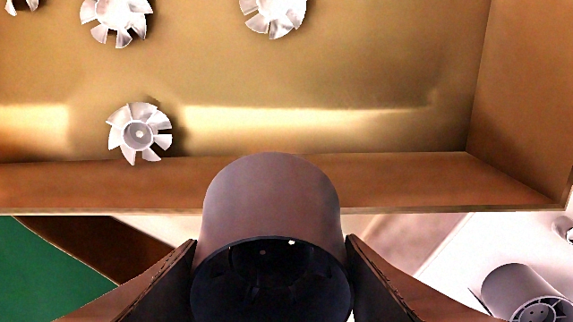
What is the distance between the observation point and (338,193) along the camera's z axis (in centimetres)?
24.3

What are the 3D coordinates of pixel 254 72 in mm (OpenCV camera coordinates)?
(-24, -66, 301)

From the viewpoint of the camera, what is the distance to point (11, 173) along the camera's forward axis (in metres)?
0.285

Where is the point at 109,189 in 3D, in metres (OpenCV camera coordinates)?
(-0.108, 0.017, 0.246)

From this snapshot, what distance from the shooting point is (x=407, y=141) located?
319 mm

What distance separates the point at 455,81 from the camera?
0.305 meters

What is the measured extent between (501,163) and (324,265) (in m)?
0.184

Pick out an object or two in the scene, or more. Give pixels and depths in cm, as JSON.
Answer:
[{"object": "white impeller", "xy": [125, 19], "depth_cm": 27.2}]

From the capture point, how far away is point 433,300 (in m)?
0.086

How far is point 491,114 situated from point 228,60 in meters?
0.193

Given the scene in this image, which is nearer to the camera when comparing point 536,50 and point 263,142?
point 536,50

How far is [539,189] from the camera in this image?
0.239 m

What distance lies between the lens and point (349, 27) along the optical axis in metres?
0.293

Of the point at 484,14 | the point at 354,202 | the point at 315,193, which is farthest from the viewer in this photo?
the point at 484,14

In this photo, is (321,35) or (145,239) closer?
(321,35)

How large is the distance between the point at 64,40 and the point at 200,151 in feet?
0.410

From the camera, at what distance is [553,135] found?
22.9 centimetres
